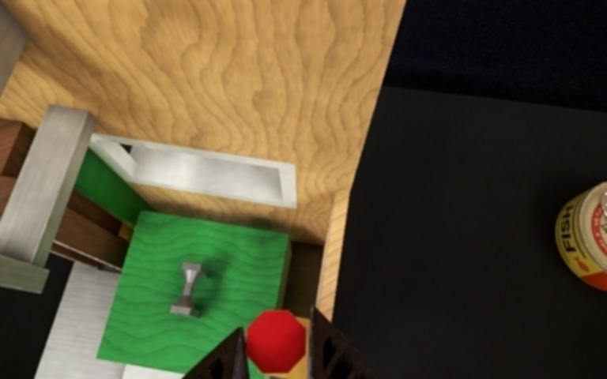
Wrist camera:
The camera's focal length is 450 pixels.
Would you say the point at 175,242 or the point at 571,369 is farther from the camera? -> The point at 571,369.
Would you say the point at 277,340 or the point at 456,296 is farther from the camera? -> The point at 456,296.
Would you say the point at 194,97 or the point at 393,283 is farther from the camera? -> The point at 393,283.
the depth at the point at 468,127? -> Approximately 363 millimetres.
